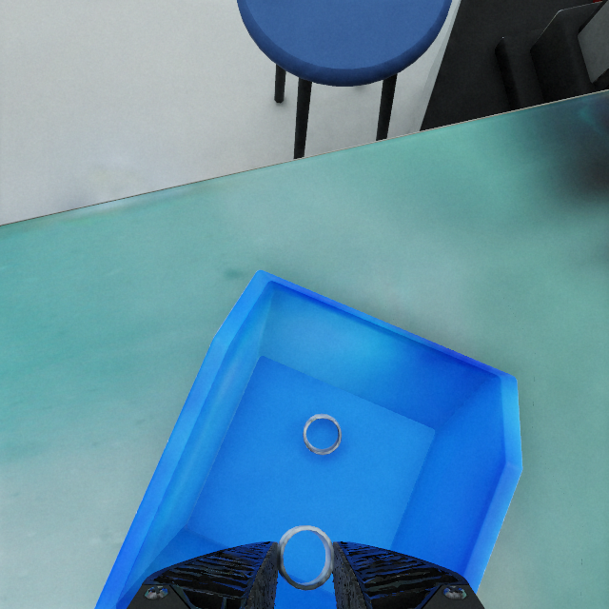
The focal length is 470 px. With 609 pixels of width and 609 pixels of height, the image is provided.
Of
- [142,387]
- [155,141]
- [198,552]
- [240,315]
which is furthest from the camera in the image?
[155,141]

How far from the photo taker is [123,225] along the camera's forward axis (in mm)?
244

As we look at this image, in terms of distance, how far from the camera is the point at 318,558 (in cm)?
22.0

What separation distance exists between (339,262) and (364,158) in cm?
5.8

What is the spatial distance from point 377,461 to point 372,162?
0.15 meters

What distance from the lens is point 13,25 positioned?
3.429 ft

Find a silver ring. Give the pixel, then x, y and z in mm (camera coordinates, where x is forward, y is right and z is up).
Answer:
[280, 565], at (144, -7, -79)

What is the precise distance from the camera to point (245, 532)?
8.70 inches

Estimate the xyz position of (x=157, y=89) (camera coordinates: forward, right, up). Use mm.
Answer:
(1030, -320, 467)

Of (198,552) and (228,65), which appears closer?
(198,552)

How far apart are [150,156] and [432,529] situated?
997 mm

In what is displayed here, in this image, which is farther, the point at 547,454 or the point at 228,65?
the point at 228,65

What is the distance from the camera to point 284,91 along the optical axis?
3.376 ft

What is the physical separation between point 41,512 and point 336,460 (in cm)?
14.3

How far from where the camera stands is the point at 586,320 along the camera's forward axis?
0.765ft

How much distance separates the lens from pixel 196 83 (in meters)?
1.03

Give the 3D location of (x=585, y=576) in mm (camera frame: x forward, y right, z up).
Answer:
(222, 132, -128)

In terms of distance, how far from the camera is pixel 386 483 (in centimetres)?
22.3
